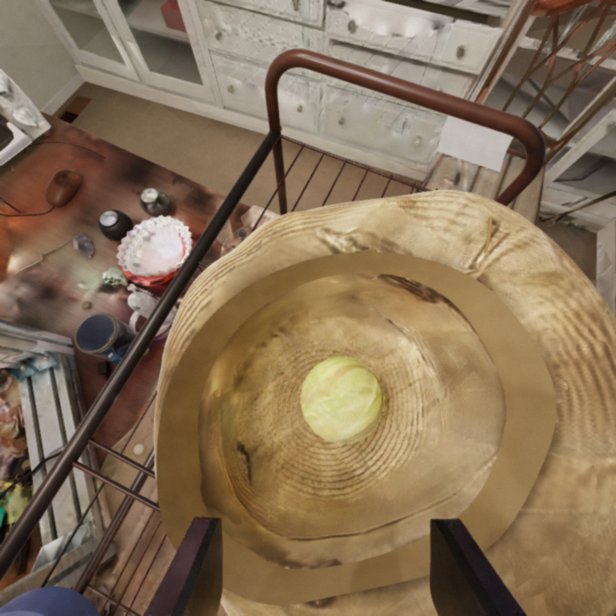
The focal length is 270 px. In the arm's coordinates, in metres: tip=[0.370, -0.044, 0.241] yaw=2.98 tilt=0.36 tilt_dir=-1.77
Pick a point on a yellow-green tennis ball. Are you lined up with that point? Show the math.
Yellow-green tennis ball: at (350, 408)
Spot straight below the gripper: (311, 442)
Gap right in the picture ≈ 0.024 m
Gap up in the picture ≈ 0.029 m
Picture right, in the arm's axes = (cos(yaw), sin(yaw)) = (cos(2.98), sin(2.98)) = (-0.987, 0.161)
Picture up, in the arm's axes = (-sin(yaw), cos(yaw)) = (-0.161, -0.987)
Move = gap right × picture right + gap up × picture up = 0.024 × (-0.987, 0.161) + 0.029 × (-0.161, -0.987) = (-0.028, -0.025) m
Target = tip + move = (0.370, -0.044) + (-0.028, -0.025) = (0.342, -0.069) m
Length of the move = √((-0.028)² + (-0.025)²) = 0.038 m
Lined up (within 0.02 m)? 0.038 ≥ 0.02, so no
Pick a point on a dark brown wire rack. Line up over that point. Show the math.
Dark brown wire rack: at (451, 102)
Spot straight below the gripper: (311, 442)
Gap right in the picture ≈ 0.124 m
Gap up in the picture ≈ 0.285 m
Picture right, in the arm's axes = (cos(yaw), sin(yaw)) = (cos(2.98), sin(2.98)) = (-0.987, 0.161)
Picture up, in the arm's axes = (-sin(yaw), cos(yaw)) = (-0.161, -0.987)
Move = gap right × picture right + gap up × picture up = 0.124 × (-0.987, 0.161) + 0.285 × (-0.161, -0.987) = (-0.168, -0.261) m
Target = tip + move = (0.370, -0.044) + (-0.168, -0.261) = (0.202, -0.305) m
Length of the move = √((-0.168)² + (-0.261)²) = 0.310 m
Lined up already (within 0.02 m)? 0.310 ≥ 0.02, so no
